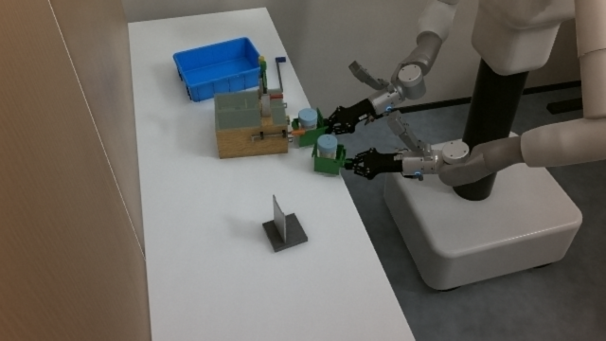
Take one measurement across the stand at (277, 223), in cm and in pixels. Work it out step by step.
Physical span ≈ 8.2 cm
Endpoints: (264, 231), (295, 215)
Apparent span = √((295 - 264)² + (231 - 215)²) = 35 px
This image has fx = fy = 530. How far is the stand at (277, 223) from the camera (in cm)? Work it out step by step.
Distance = focal length · physical span / apparent span = 530 · 8.2 / 35 = 124.2 cm
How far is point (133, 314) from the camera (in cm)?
89.3
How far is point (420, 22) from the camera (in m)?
1.484
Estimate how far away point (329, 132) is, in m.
1.406
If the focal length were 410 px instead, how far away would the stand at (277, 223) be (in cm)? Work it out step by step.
Distance = focal length · physical span / apparent span = 410 · 8.2 / 35 = 96.1 cm
